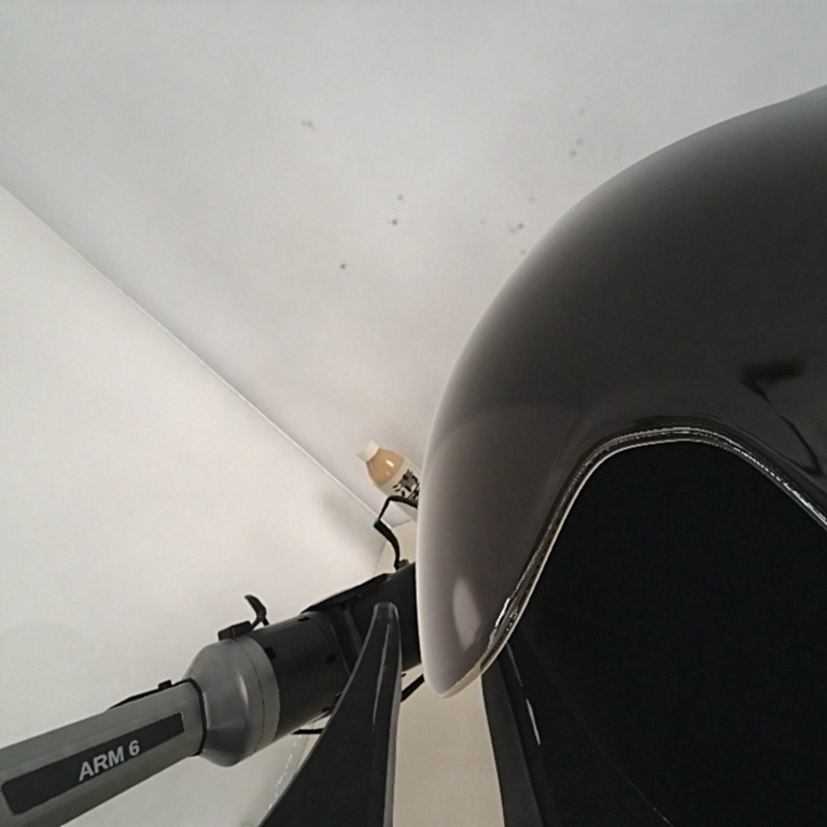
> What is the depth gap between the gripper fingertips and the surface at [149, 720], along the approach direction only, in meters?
0.041 meters.
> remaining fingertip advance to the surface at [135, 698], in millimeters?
64 millimeters.
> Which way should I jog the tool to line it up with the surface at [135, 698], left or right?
Left.
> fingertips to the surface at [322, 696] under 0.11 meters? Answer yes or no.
No.
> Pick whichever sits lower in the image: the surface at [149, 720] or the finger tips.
The surface at [149, 720].
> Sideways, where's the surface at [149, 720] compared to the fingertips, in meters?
0.120 meters to the left.
